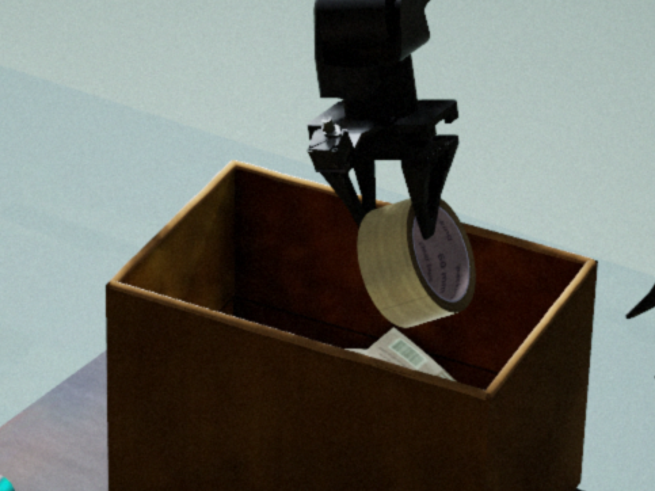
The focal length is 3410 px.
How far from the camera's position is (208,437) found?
9.227 feet

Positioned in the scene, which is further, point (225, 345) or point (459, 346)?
point (459, 346)

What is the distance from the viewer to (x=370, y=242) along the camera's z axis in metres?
2.630

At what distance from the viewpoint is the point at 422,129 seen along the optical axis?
2.580 meters

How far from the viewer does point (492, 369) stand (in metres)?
2.931

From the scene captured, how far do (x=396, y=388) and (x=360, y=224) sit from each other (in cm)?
13.9

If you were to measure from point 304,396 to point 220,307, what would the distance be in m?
0.279

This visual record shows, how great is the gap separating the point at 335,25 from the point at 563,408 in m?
0.445

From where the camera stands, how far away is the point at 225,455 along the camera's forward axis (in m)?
2.812

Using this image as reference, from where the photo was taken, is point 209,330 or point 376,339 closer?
point 209,330

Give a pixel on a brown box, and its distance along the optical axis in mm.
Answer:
[427, 465], 2718 mm

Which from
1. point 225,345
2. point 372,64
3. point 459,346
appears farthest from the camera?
point 459,346

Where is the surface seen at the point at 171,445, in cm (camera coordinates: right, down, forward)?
(-13.0, 16.6, 283.5)

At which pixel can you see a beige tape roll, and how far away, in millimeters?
[396, 276], 2616 millimeters

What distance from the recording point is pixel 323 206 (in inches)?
115.52

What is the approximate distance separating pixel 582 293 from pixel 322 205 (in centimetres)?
25.5

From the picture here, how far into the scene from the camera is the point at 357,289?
2959 millimetres

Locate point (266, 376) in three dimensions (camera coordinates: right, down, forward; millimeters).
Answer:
(-49, 106, 2752)

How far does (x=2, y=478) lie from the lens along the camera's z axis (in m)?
2.879
